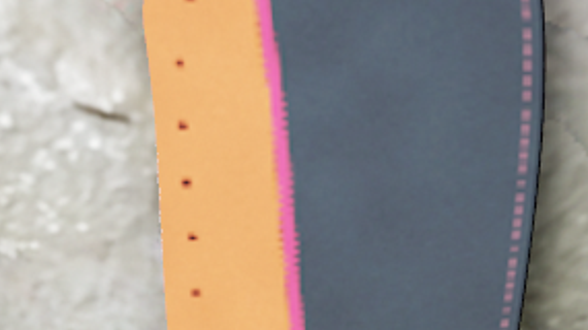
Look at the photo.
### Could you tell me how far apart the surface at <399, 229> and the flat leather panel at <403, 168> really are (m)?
0.013 m

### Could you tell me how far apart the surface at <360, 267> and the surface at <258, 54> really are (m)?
0.047 m

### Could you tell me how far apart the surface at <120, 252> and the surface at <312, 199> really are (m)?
0.042 m

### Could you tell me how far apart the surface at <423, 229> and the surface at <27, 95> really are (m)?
0.077 m

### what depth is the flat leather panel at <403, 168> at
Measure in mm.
157 mm

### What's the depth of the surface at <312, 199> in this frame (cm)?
16.2 cm

